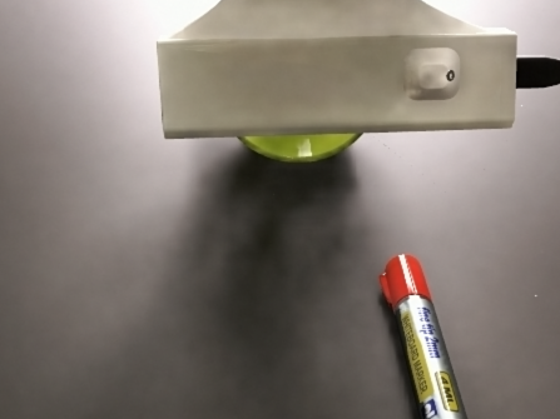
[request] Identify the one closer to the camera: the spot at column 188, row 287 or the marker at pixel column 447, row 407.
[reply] The marker at pixel column 447, row 407
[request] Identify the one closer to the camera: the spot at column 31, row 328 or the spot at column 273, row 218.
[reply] The spot at column 31, row 328
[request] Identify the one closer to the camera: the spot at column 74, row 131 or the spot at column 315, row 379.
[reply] The spot at column 315, row 379
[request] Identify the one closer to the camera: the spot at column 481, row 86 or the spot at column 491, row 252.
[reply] The spot at column 481, row 86
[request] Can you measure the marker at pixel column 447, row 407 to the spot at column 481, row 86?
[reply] 121 millimeters
